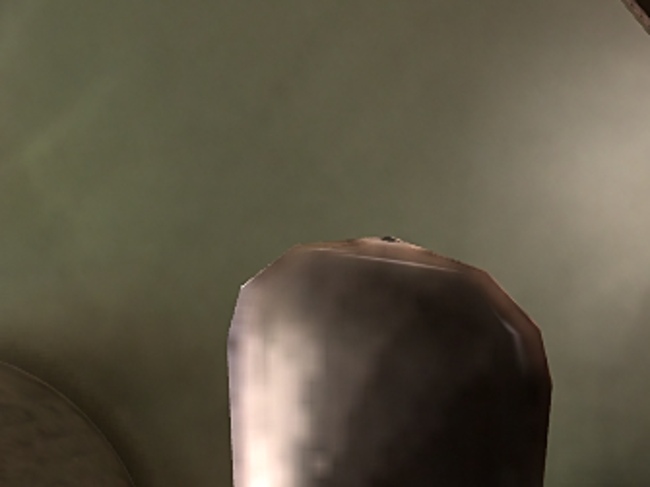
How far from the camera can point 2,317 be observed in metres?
0.406

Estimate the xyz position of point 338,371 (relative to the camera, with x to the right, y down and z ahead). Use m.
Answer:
(0.001, 0.006, 0.062)

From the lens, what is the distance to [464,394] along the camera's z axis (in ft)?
0.197

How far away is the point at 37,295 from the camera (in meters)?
0.402

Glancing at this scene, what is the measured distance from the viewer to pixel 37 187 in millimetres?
400

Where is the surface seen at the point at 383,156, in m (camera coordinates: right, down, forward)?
(0.015, -0.023, 0.362)

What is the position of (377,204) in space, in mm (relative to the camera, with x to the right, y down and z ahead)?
(14, -10, 363)

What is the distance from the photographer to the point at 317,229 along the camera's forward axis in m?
0.370

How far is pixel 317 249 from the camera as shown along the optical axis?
0.060 m

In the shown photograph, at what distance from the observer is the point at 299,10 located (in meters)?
0.368

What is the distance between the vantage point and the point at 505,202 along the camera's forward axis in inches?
13.79

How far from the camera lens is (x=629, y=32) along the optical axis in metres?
0.337

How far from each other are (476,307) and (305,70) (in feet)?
1.031
